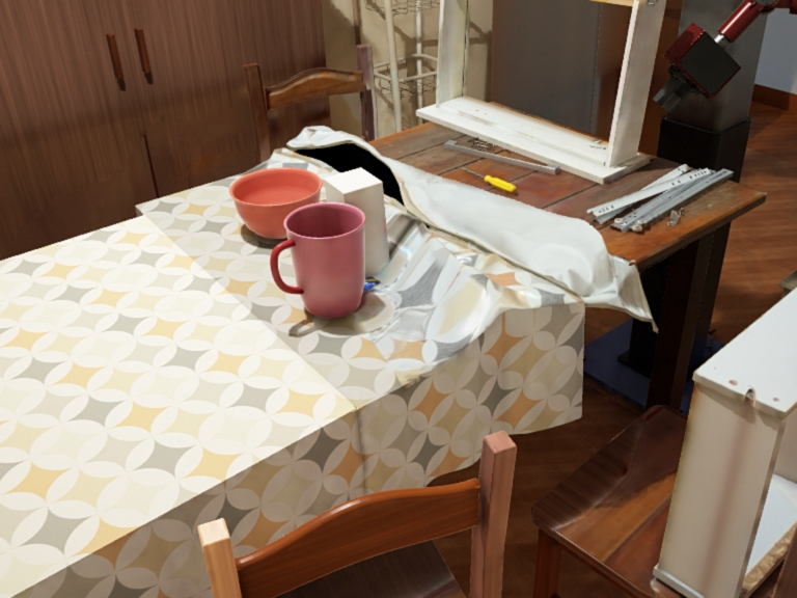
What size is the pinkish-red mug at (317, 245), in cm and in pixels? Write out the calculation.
True size: about 18.1 cm
Endpoints: (317, 202), (317, 316)
Size in pixels = 316 - 202 = 114 px
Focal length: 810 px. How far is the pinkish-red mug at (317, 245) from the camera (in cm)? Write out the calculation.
Depth = focal length * true size / size in pixels = 810 * 18.1 / 114 = 128.6 cm
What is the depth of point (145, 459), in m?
1.032
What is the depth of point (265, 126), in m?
2.185
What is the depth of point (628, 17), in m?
2.891
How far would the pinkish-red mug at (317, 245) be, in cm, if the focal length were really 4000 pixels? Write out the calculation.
Depth = focal length * true size / size in pixels = 4000 * 18.1 / 114 = 635.1 cm
